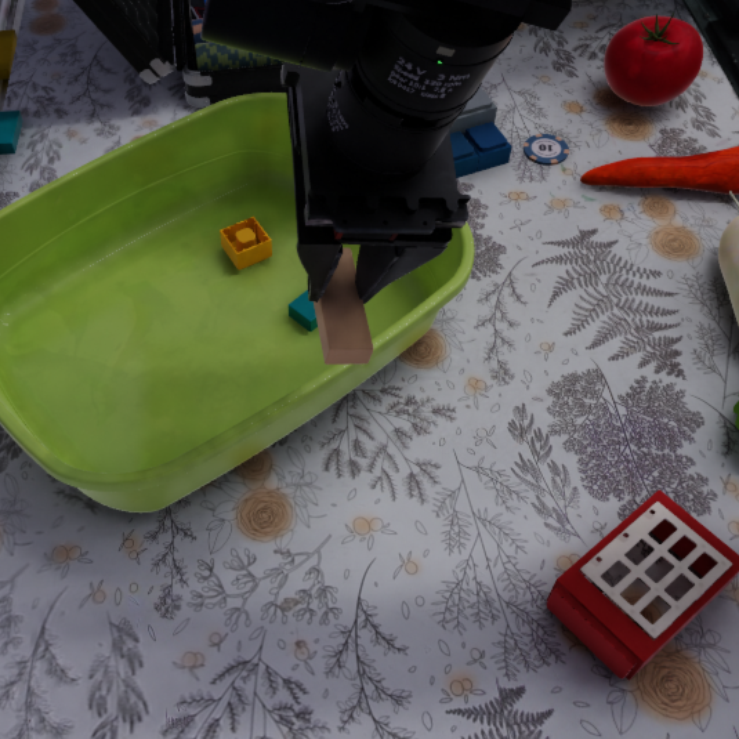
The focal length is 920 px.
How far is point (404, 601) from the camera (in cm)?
58.4
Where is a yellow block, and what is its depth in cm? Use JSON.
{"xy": [8, 42], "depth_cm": 98.6}
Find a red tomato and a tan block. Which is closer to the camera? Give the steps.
Red tomato: pixel (636, 60), depth ~ 81.2 cm
Tan block: pixel (343, 315), depth ~ 51.7 cm
Depths: 51.7 < 81.2
Closer: tan block
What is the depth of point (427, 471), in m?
0.640
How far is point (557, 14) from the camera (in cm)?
35.6
